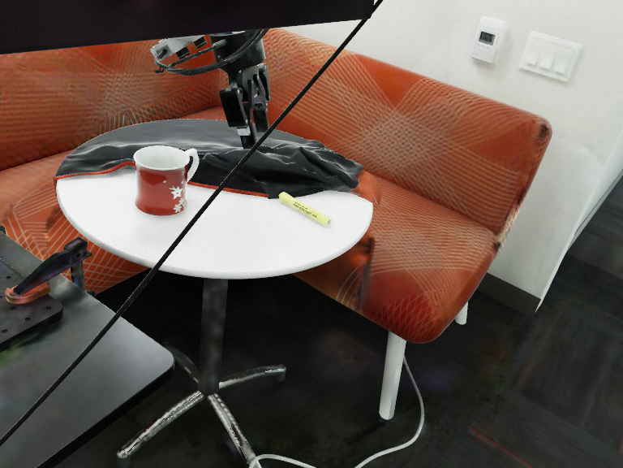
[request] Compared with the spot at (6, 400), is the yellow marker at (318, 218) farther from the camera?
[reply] yes
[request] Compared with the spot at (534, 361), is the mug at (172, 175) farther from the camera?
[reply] no
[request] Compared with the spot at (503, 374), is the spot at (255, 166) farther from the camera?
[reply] no
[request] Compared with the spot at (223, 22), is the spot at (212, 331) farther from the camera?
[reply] yes
